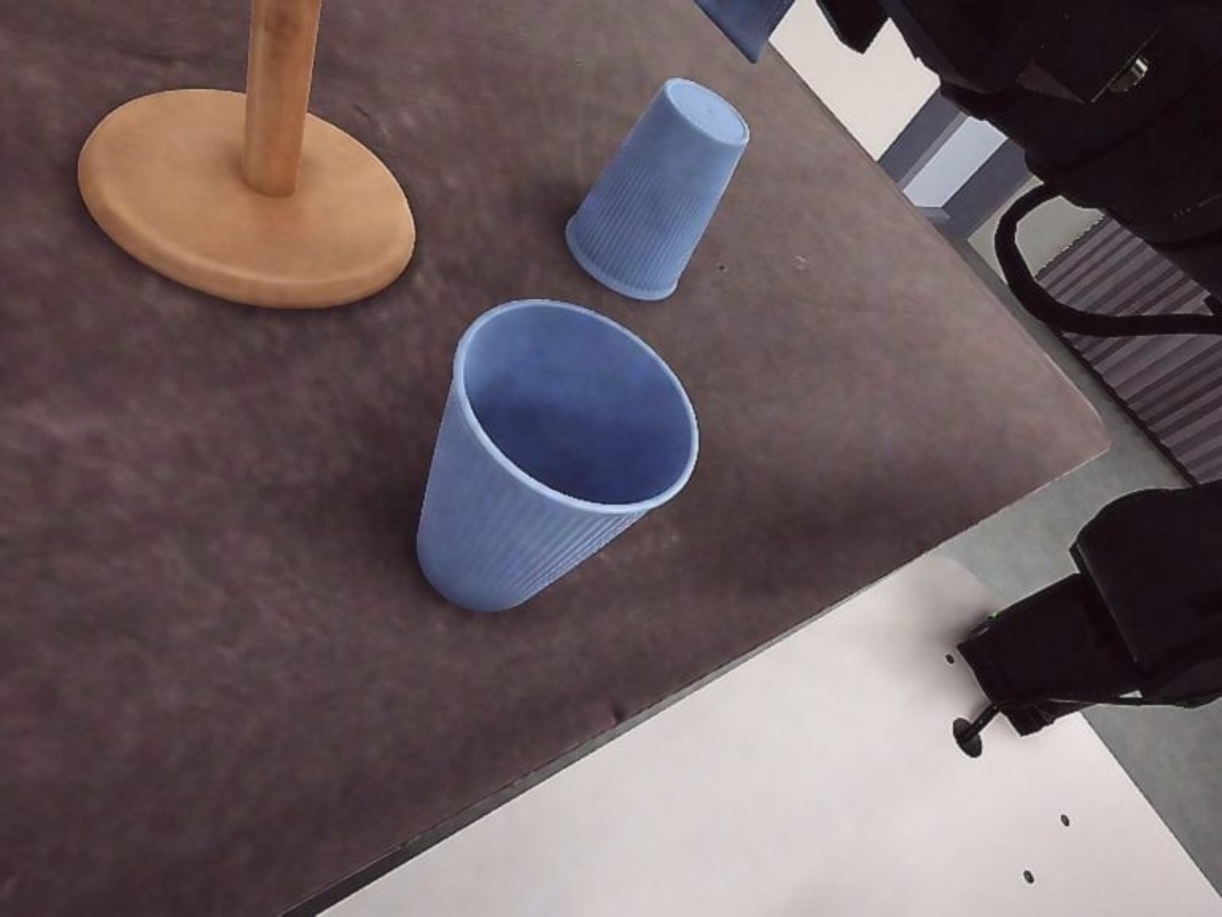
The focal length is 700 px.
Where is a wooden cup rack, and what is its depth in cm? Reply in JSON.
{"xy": [221, 206], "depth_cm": 31.9}
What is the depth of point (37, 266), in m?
0.277
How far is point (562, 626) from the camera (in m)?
0.291
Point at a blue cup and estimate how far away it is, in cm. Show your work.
Position in the image: (544, 405)
Opposite edges: (535, 593), (596, 312)
Size in pixels = sqrt((596 - 535)**2 + (593 - 312)**2) = 288 px
Actual size ~ 10.3 cm
Distance from the camera = focal length * actual size / size in pixels = 700 * 10.3 / 288 = 25.0 cm
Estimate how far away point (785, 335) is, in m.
0.498
